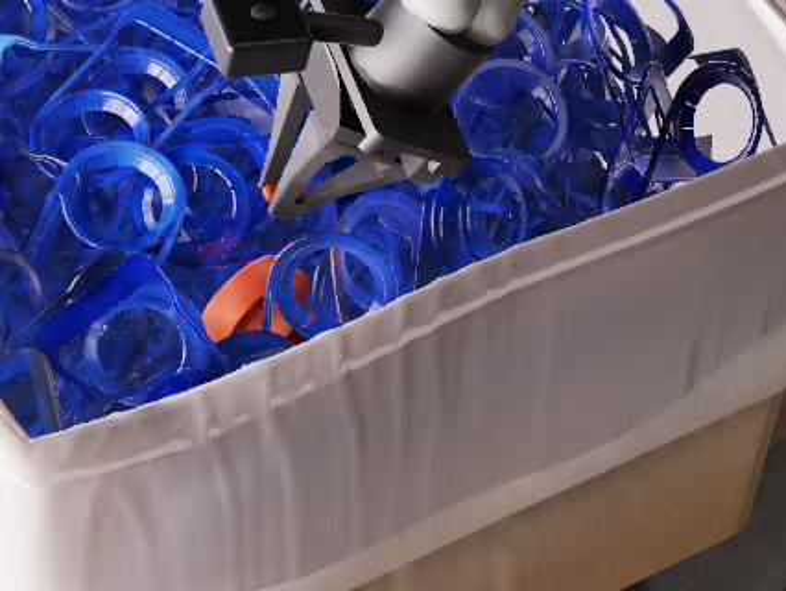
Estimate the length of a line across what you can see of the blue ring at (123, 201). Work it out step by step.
True size ≈ 7.0 cm
Endpoints: (48, 197), (186, 206)
Size in the image = √((186 - 48)² + (206 - 197)²) = 138 px
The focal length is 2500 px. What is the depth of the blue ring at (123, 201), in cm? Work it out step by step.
Distance from the camera = focal length · true size / size in the image = 2500 · 7.0 / 138 = 126.8 cm
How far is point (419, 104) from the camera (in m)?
1.204
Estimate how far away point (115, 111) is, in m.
1.309
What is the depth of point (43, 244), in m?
1.270
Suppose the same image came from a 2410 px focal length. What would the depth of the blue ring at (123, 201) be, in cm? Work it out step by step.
Distance from the camera = focal length · true size / size in the image = 2410 · 7.0 / 138 = 122.2 cm
